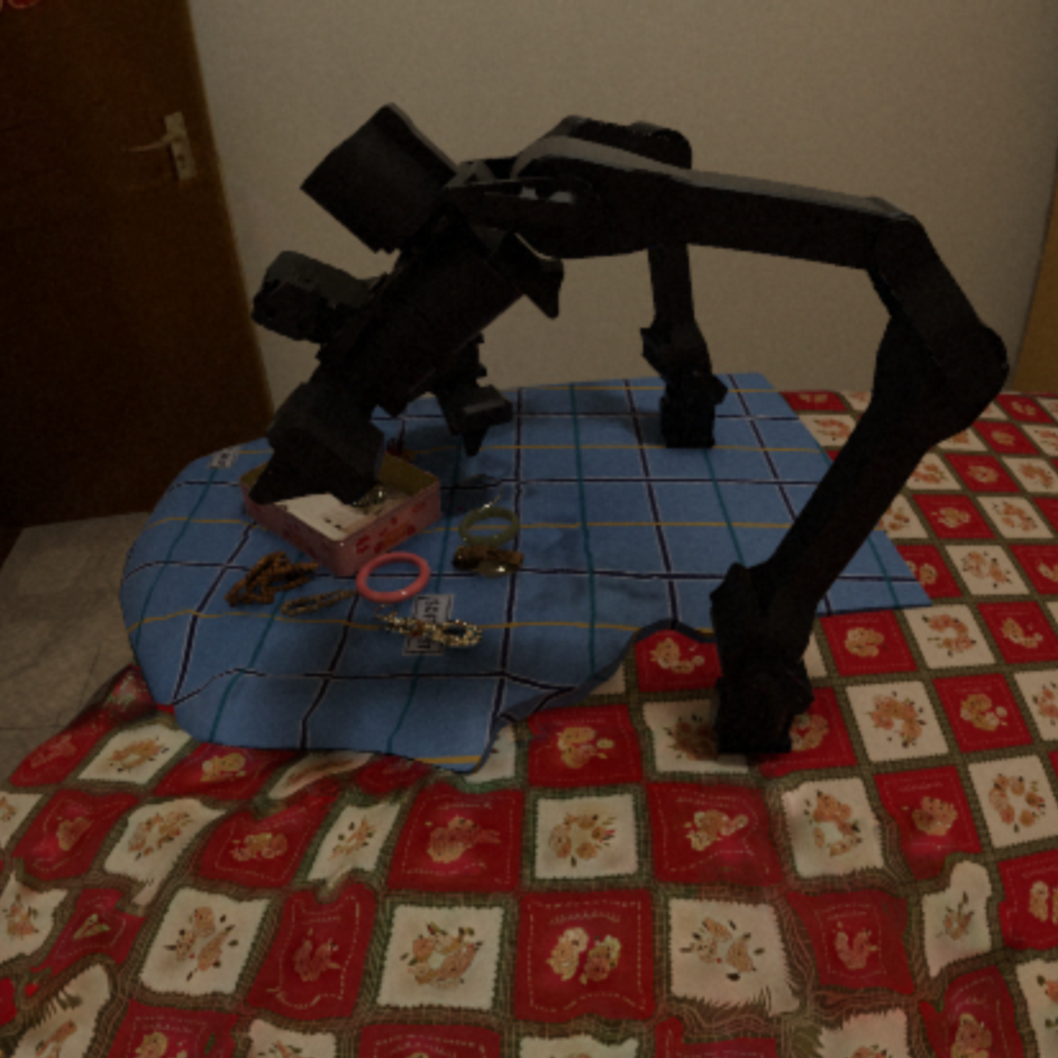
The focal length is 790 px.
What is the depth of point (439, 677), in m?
0.687
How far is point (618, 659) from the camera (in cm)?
70.5
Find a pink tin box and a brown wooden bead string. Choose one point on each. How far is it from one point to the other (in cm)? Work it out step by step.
Pink tin box: pixel (295, 529), depth ≈ 85.8 cm
Brown wooden bead string: pixel (277, 567), depth ≈ 81.9 cm
Difference across the image ≈ 4.6 cm
Depth difference = 85.8 − 81.9 = 3.9 cm
Straight-line distance = √(difference across the image² + depth difference²) = √(4.6² + 3.9²) = 6.0 cm
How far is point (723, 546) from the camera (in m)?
0.795
